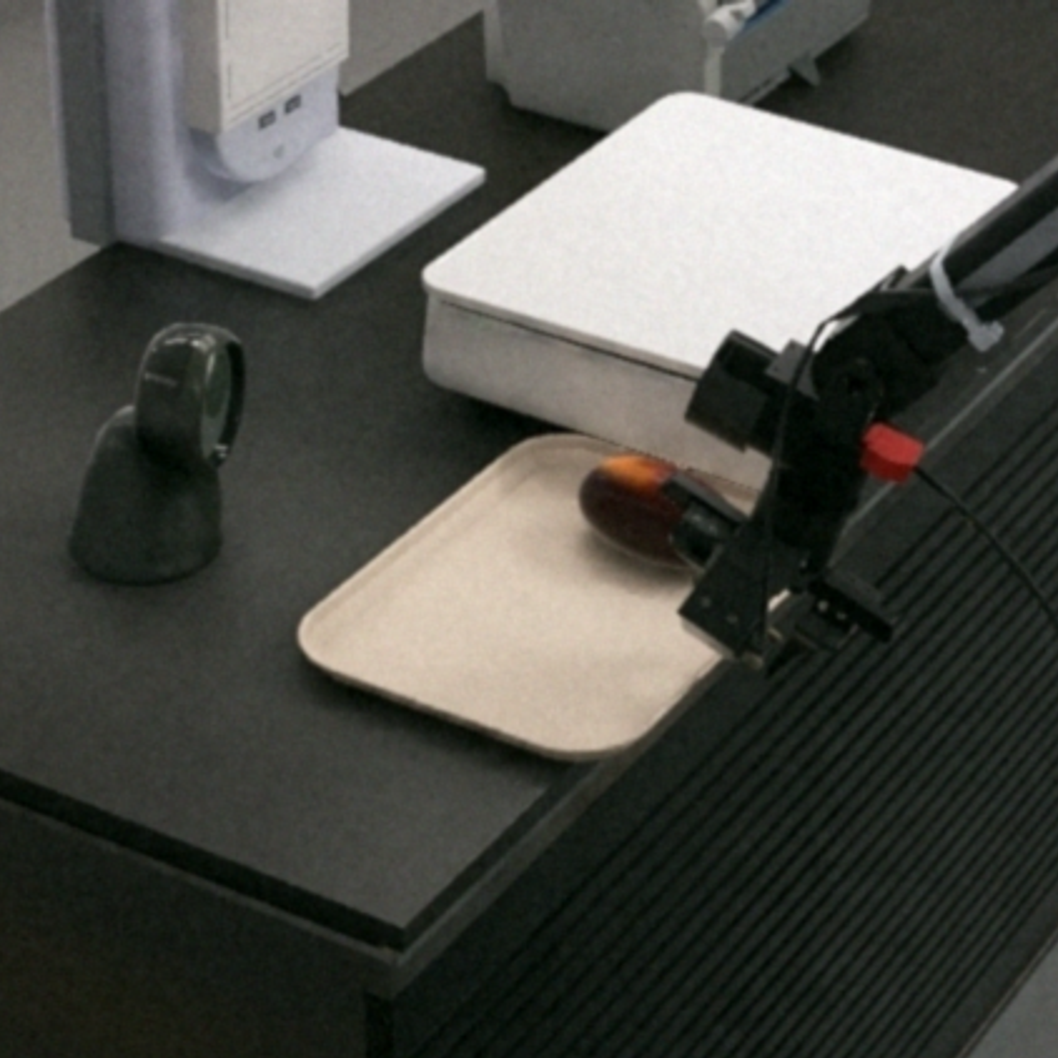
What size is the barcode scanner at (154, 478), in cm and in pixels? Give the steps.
Real span ≈ 17.3 cm
Endpoints: (138, 586), (177, 323)
Span in the image = √((177 − 138)² + (586 − 323)²) = 266 px
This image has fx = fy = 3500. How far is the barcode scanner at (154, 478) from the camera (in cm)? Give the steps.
Depth = focal length × real span / span in the image = 3500 × 17.3 / 266 = 227.6 cm
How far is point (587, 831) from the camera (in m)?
2.187
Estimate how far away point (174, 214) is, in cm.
266.1
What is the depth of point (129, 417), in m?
2.289
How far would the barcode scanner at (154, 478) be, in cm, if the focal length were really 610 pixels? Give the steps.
Depth = focal length × real span / span in the image = 610 × 17.3 / 266 = 39.7 cm
